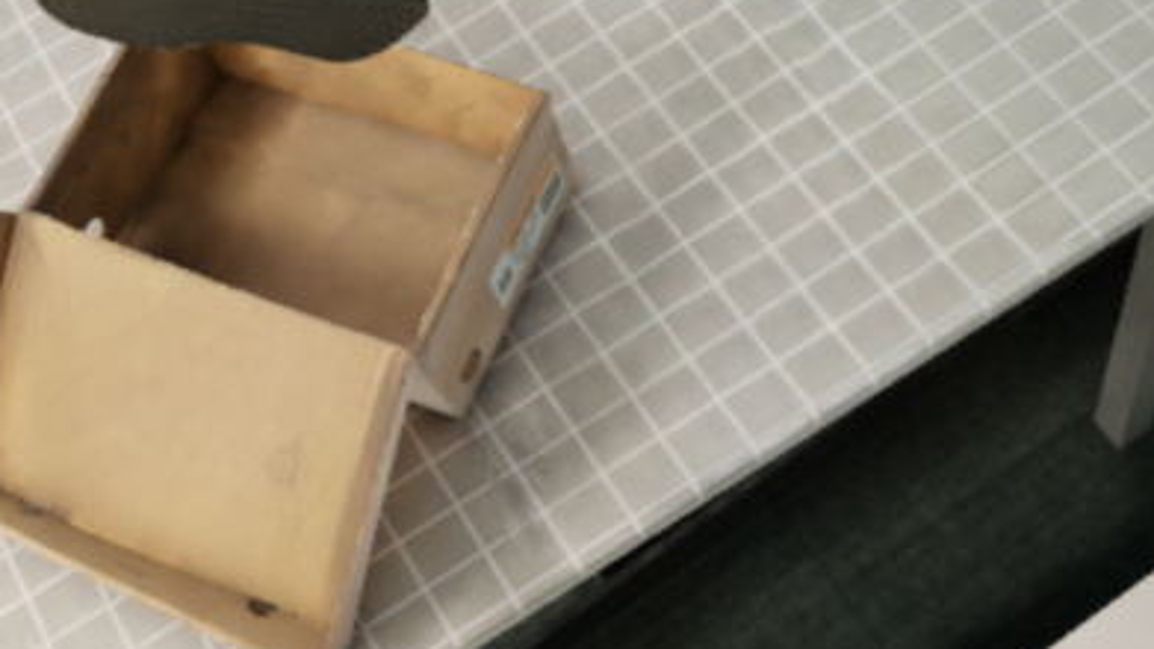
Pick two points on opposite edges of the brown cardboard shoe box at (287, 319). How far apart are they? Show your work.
True span ≈ 34.2 cm
Opposite edges: (29, 192), (465, 408)
Span in the image = √((465 - 29)² + (408 - 192)²) = 487 px
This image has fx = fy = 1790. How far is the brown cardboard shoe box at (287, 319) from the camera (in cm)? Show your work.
Depth = focal length × true span / span in the image = 1790 × 34.2 / 487 = 125.7 cm
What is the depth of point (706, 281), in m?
1.281
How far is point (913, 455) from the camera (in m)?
1.983
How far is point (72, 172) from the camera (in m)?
1.277
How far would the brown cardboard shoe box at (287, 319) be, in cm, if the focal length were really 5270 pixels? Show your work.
Depth = focal length × true span / span in the image = 5270 × 34.2 / 487 = 370.1 cm
